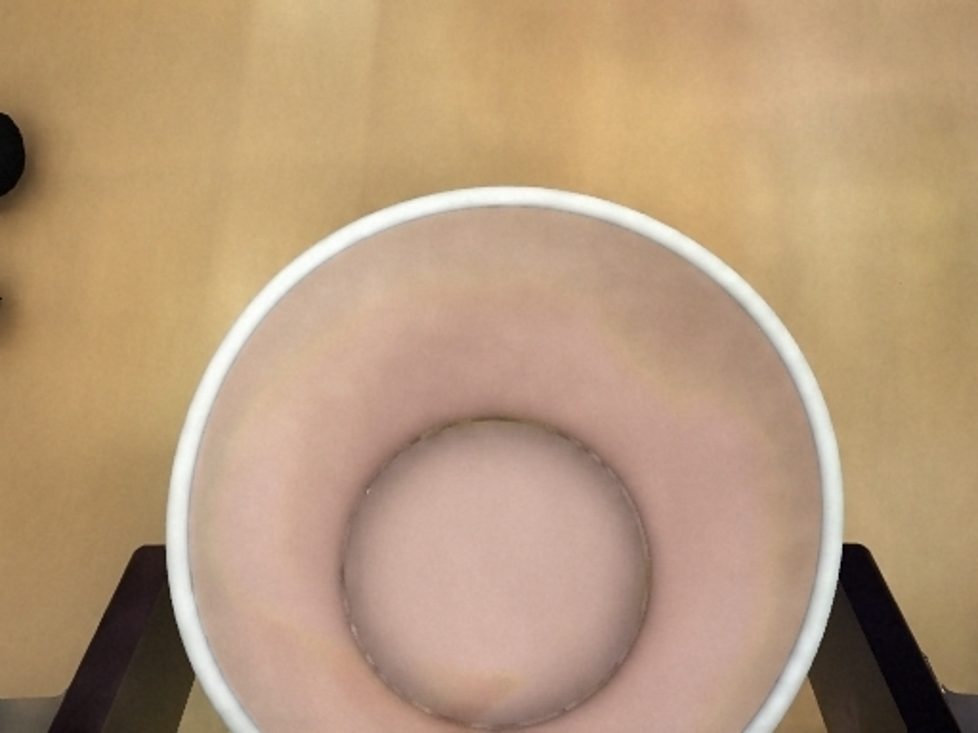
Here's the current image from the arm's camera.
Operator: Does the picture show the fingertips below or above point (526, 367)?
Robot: In the picture, the fingertips are below point (526, 367).
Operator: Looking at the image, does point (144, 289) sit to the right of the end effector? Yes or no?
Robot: no
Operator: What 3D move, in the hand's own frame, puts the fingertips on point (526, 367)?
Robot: 0.4 cm to the right, 1.3 cm up and 3.3 cm forward in the gripper frame.
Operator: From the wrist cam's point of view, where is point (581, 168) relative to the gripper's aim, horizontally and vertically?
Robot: I'd say 1.7 cm to the right and 2.9 cm up.
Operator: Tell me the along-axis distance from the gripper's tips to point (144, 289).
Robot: Close to 7.5 cm.
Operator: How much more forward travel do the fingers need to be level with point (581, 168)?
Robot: 9.3 cm along the approach axis.
